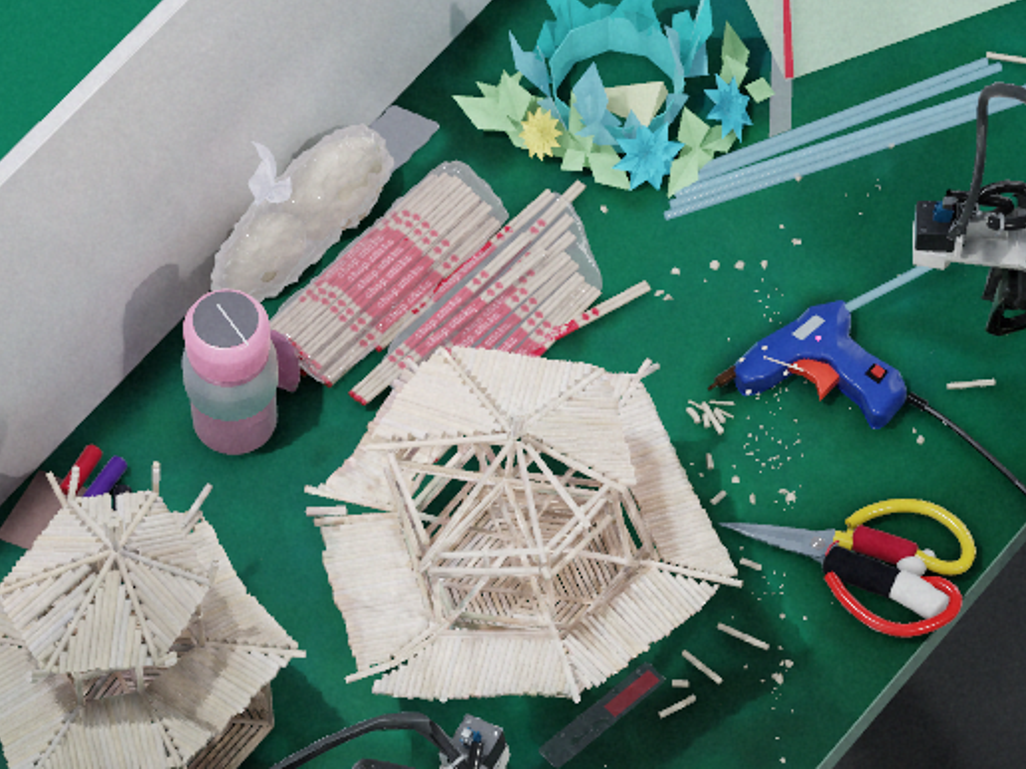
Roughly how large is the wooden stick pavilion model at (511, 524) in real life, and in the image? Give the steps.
Physical size ≈ 27.3 cm
Edge pixels: (326, 569), (687, 482)
Size in pixels = sqrt((687 - 326)^2 + (569 - 482)^2) = 371 px
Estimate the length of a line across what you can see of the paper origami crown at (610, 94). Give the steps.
Physical size ≈ 14.5 cm
Edge pixels: (571, 170), (653, 11)
Size in pixels = sqrt((653 - 571)^2 + (170 - 11)^2) = 179 px
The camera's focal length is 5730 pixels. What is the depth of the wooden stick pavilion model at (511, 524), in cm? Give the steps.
Depth = focal length * physical size / size in pixels = 5730 * 27.3 / 371 = 421.6 cm
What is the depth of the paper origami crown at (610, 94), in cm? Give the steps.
Depth = focal length * physical size / size in pixels = 5730 * 14.5 / 179 = 464.2 cm
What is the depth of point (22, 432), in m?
4.271
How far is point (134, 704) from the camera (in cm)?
409.1
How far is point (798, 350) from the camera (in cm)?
437.8
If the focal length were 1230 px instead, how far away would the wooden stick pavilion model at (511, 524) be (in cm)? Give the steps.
Depth = focal length * physical size / size in pixels = 1230 * 27.3 / 371 = 90.5 cm
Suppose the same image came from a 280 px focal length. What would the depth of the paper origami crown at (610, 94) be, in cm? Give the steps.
Depth = focal length * physical size / size in pixels = 280 * 14.5 / 179 = 22.7 cm
